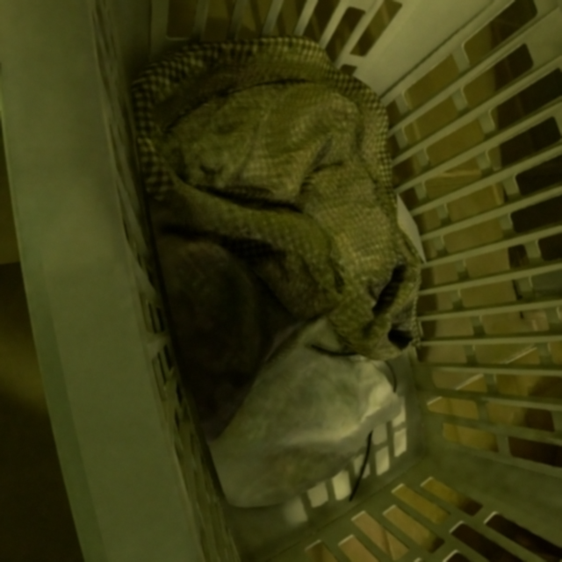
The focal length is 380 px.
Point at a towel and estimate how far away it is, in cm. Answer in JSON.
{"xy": [332, 231], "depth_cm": 35.6}
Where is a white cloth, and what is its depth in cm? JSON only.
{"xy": [293, 446], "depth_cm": 35.8}
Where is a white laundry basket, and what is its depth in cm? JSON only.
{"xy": [97, 413], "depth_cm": 10.0}
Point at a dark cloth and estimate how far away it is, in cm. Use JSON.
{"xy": [209, 319], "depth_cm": 27.4}
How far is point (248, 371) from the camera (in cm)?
29.0
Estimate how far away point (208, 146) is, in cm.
29.7
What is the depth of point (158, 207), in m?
0.273
